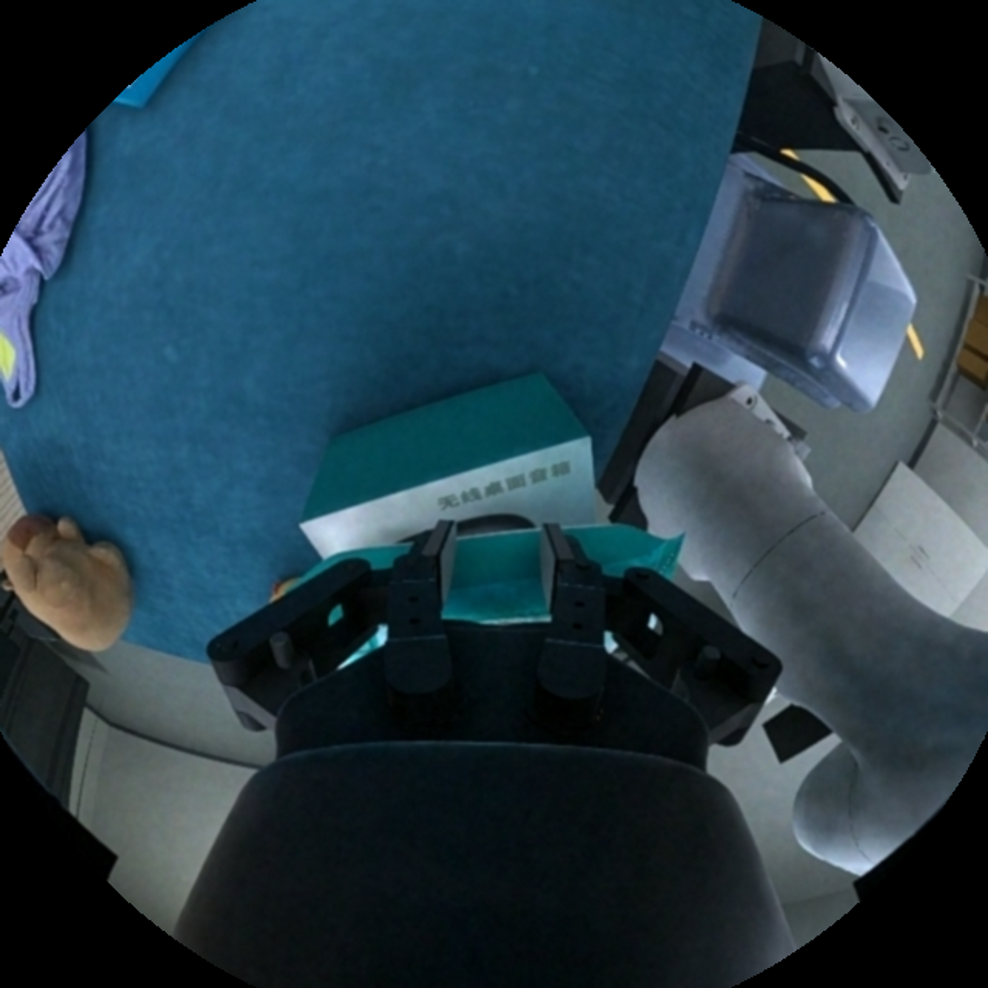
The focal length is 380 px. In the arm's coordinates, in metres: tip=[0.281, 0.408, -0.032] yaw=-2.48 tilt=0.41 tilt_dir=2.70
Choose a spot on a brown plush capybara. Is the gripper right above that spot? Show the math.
Brown plush capybara: at (94, 612)
Where the gripper would land: (482, 484)
Gap right in the image ≈ -0.407 m
Gap up in the image ≈ -0.124 m
Image right, in the arm's axes = (cos(yaw), sin(yaw)) = (cos(-2.48), sin(-2.48)) = (-0.789, -0.614)
Image up, in the arm's axes = (-sin(yaw), cos(yaw)) = (0.614, -0.789)
Move = gap right × image right + gap up × image up = -0.407 × (-0.789, -0.614) + (-0.124) × (0.614, -0.789) = (0.245, 0.348) m
New position = tip + move = (0.281, 0.408) + (0.245, 0.348) = (0.526, 0.756) m
Distance to move = √(0.245² + 0.348²) = 0.426 m
Lined up (within 0.02 m)? 0.426 ≥ 0.02, so no
